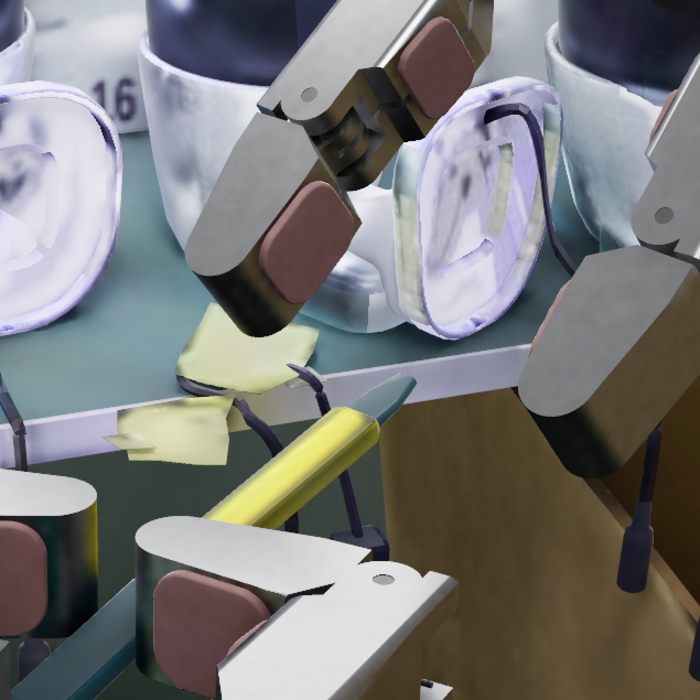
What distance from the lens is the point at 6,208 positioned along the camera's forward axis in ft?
2.902

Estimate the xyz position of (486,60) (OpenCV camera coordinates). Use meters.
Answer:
(0.063, -0.134, 1.107)

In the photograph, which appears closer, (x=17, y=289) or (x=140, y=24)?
(x=17, y=289)

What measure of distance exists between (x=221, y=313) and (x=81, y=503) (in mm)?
336

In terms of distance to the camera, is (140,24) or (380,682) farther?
(140,24)

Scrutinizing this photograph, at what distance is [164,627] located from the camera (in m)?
0.548

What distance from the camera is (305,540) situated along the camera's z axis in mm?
554

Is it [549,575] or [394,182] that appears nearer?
[394,182]

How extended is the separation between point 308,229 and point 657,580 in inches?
13.56

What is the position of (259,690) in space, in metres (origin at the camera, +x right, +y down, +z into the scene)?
(-0.018, 0.069, 0.490)

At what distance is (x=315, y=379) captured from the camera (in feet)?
2.822

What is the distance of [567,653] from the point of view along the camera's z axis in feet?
3.492

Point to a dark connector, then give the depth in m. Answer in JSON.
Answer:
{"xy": [357, 529], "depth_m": 0.877}

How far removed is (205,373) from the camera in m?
0.861

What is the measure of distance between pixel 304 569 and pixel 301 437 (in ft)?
0.269

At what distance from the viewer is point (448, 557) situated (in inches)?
48.13

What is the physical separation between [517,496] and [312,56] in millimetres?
452

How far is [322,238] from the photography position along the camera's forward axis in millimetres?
668
